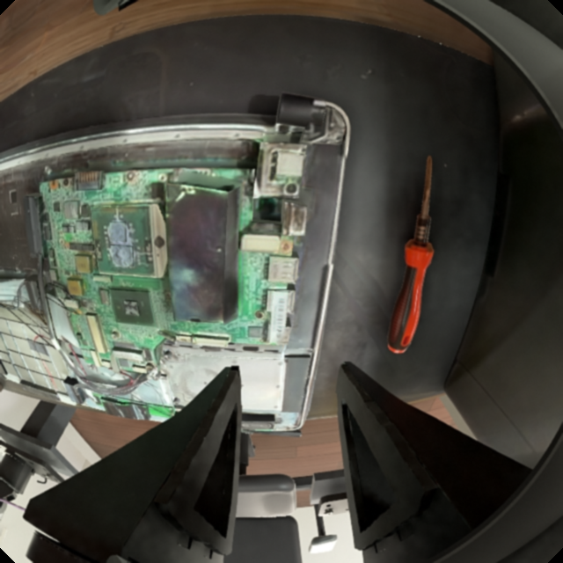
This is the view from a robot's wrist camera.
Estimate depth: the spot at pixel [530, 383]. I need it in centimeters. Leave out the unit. 11.1
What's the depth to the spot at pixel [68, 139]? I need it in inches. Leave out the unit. 4.2
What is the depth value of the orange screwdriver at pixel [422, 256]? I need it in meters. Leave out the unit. 0.142
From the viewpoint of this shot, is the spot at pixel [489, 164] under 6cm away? Nope.
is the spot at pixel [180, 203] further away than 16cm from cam Nope.
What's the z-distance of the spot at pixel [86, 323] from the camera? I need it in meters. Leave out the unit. 0.145
